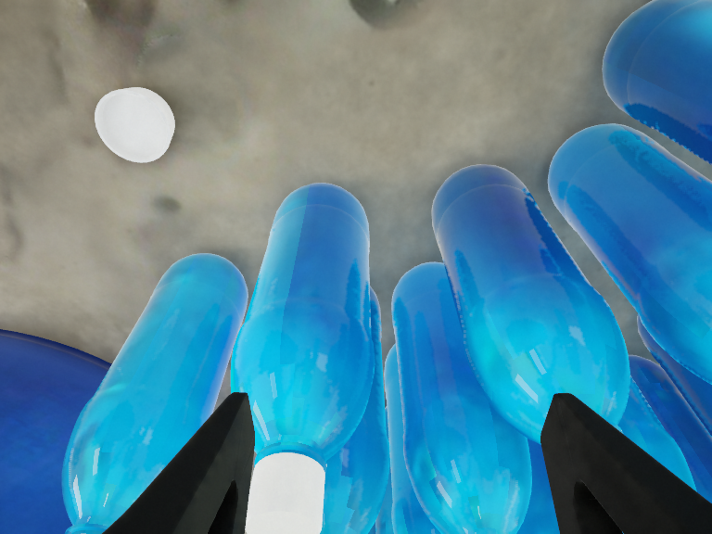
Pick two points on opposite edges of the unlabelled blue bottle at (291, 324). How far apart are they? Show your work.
Physical span ~ 6.6 cm
Edge pixels: (244, 321), (370, 331)
Span in the image = sqrt((370 - 244)**2 + (331 - 321)**2) = 126 px
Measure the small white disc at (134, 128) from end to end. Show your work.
Physical span ~ 5.4 cm
Edge pixels: (134, 87), (134, 162)
Span in the image = 162 - 87 = 75 px
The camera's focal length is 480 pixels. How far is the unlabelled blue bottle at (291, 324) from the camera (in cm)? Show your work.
Distance = focal length * physical span / span in the image = 480 * 6.6 / 126 = 25.1 cm
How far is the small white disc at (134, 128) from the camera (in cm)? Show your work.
Distance = focal length * physical span / span in the image = 480 * 5.4 / 75 = 34.6 cm
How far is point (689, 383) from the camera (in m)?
0.38
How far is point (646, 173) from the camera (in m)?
0.28
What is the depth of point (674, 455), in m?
0.29
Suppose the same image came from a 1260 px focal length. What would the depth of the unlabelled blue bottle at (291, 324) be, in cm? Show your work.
Distance = focal length * physical span / span in the image = 1260 * 6.6 / 126 = 66.0 cm
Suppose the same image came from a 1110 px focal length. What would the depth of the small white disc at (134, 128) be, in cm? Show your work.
Distance = focal length * physical span / span in the image = 1110 * 5.4 / 75 = 79.9 cm
